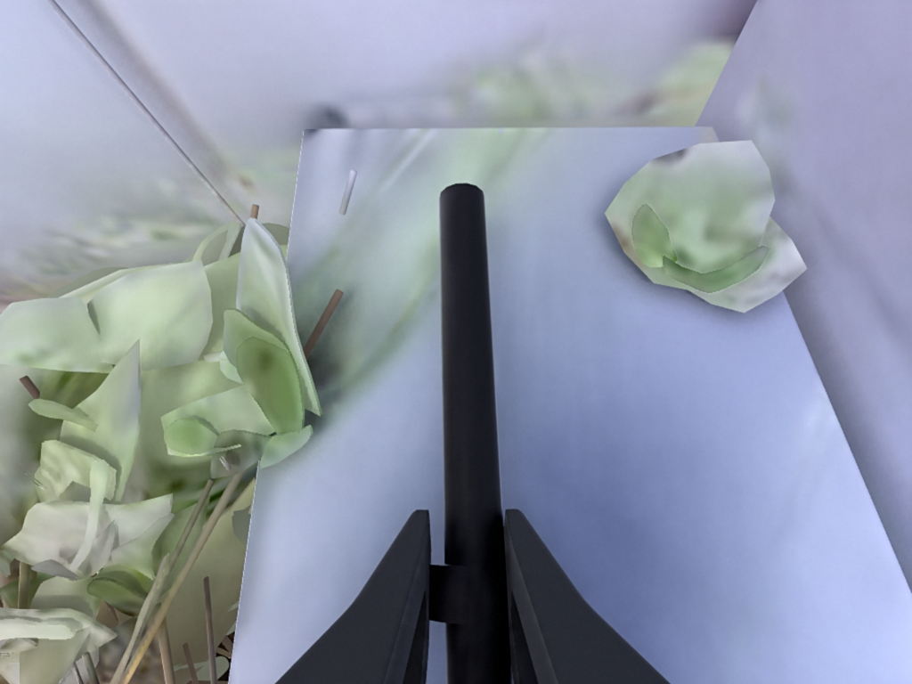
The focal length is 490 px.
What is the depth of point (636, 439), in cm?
15.7
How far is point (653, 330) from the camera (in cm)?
17.5
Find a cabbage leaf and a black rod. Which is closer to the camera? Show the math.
Cabbage leaf: pixel (704, 226), depth ≈ 16.8 cm
Black rod: pixel (474, 456), depth ≈ 10.1 cm
Depths: 10.1 < 16.8
Closer: black rod
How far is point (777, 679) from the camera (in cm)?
12.7
